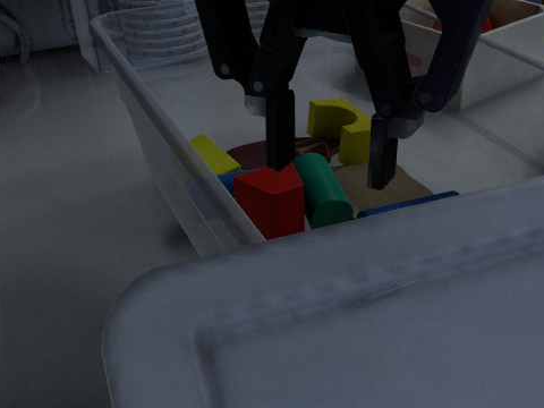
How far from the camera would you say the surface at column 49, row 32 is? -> 73.7 cm.
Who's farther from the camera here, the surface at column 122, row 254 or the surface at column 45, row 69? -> The surface at column 45, row 69.
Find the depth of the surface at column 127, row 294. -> 18.8 cm.
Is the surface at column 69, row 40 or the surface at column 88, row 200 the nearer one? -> The surface at column 88, row 200.
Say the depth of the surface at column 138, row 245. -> 43.4 cm.
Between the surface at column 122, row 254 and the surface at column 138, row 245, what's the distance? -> 1.2 cm.
